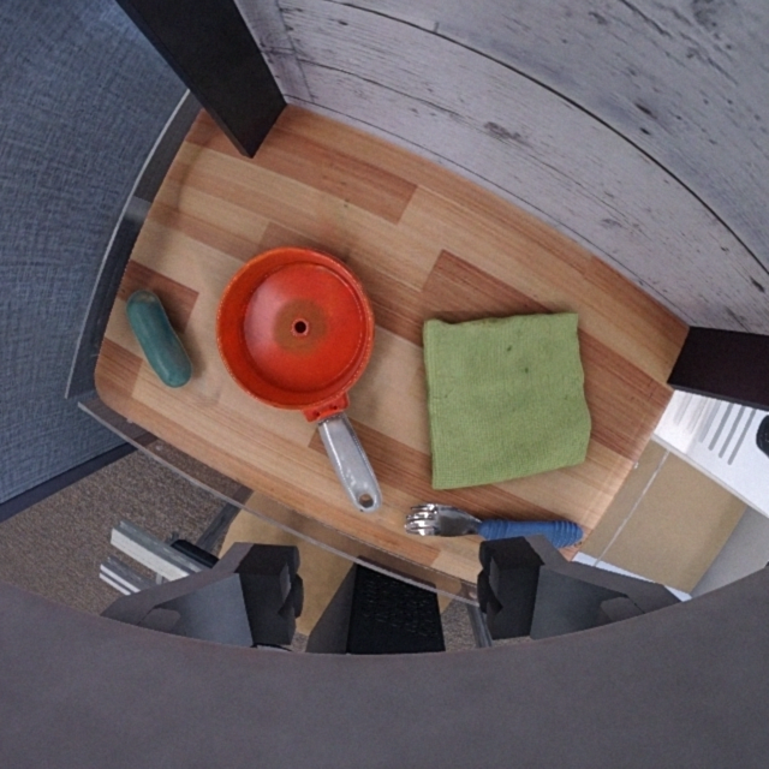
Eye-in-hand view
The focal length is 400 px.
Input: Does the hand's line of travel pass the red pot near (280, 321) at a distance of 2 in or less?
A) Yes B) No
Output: B) No
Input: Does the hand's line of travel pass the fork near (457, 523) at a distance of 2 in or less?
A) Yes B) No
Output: B) No
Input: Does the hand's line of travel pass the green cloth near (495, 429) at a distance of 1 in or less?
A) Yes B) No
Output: B) No
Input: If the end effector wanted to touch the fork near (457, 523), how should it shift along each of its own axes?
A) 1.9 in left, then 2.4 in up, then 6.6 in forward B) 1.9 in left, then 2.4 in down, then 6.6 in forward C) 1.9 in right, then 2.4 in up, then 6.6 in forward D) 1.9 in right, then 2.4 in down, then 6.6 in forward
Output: D) 1.9 in right, then 2.4 in down, then 6.6 in forward
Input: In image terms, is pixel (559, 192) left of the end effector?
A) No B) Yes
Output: A) No
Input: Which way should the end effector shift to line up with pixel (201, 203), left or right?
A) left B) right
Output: A) left
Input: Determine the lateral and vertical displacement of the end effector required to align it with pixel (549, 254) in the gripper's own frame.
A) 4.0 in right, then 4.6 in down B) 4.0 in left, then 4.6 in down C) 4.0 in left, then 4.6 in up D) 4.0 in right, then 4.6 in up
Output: D) 4.0 in right, then 4.6 in up
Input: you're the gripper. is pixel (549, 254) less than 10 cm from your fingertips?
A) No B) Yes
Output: A) No
